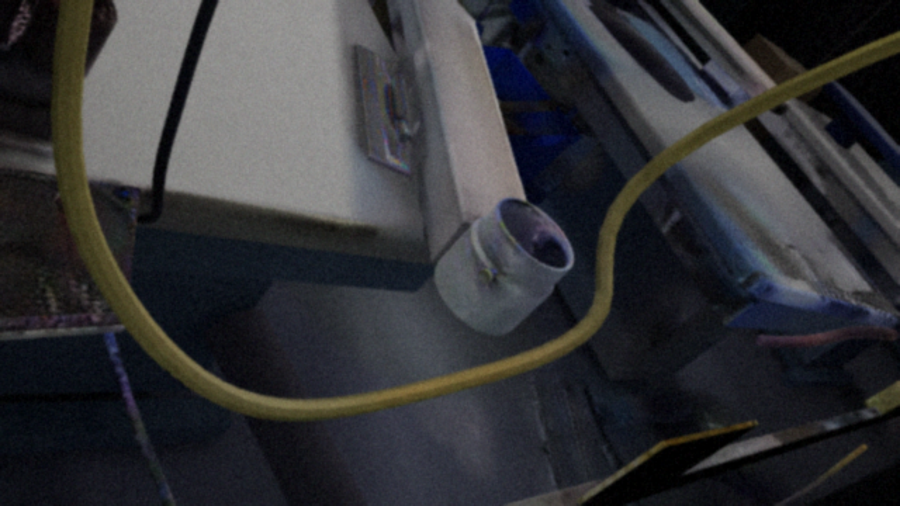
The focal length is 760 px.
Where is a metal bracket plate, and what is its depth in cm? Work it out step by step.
Position in the image: (388, 121)
Opposite edges: (362, 112), (407, 107)
Size in pixels = √((407 − 362)² + (112 − 107)²) = 45 px
Real size ≈ 6.1 cm
Depth = focal length × real size ÷ size in pixels = 760 × 6.1 ÷ 45 = 103.0 cm
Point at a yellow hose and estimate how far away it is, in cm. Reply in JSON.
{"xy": [76, 194], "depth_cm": 32.7}
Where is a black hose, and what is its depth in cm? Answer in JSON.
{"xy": [180, 92], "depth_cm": 52.2}
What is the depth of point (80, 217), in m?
0.33
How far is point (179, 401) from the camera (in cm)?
135.5
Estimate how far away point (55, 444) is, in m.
1.21
